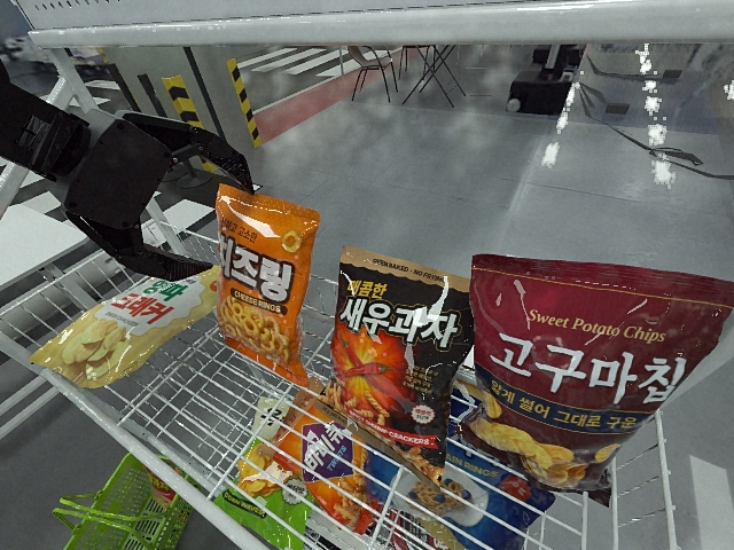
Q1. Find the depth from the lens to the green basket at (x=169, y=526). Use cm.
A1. 92.9

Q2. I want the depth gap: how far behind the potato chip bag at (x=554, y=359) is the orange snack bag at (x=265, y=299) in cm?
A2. 13.1

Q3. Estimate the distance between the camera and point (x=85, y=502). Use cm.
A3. 109.7

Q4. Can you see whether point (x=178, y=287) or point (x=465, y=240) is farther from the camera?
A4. point (x=465, y=240)

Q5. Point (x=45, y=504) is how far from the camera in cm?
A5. 110.1

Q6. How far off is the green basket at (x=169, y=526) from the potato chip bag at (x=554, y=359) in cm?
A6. 123.5

